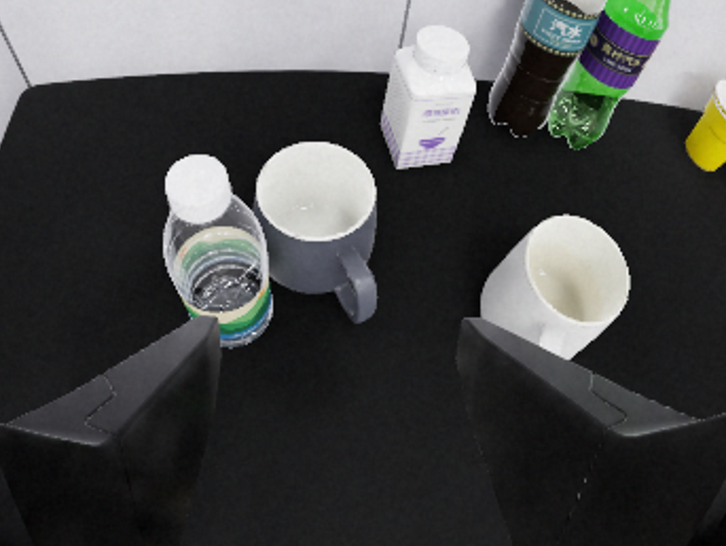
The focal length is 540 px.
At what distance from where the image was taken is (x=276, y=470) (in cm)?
35.5

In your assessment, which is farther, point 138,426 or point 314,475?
point 314,475

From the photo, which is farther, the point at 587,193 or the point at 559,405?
the point at 587,193

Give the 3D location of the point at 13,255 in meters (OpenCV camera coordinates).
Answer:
(-0.300, -0.015, 0.397)

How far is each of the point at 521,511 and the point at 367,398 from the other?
0.31 m

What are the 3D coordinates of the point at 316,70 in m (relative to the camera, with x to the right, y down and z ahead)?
(-0.044, -0.205, 0.520)

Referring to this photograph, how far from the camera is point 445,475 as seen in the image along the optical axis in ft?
1.21

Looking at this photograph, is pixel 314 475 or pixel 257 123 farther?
pixel 257 123

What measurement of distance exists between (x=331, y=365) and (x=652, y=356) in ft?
0.92

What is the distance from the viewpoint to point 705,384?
42.0 centimetres

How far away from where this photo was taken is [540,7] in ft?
1.24

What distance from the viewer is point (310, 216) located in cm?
43.8

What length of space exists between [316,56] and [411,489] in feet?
1.32

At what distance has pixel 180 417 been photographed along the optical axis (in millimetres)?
79

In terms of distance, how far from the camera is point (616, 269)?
366mm

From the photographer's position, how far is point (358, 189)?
40.1 cm

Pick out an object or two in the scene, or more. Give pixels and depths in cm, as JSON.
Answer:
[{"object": "clear water bottle", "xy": [212, 252], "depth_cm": 26.8}, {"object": "white bottle", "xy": [434, 68], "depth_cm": 38.1}, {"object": "grey mug", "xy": [320, 191], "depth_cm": 43.1}, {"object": "green bottle", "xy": [638, 26], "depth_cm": 36.2}, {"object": "cola bottle", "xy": [519, 92], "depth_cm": 45.7}]

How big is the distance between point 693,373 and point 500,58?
35.8 centimetres
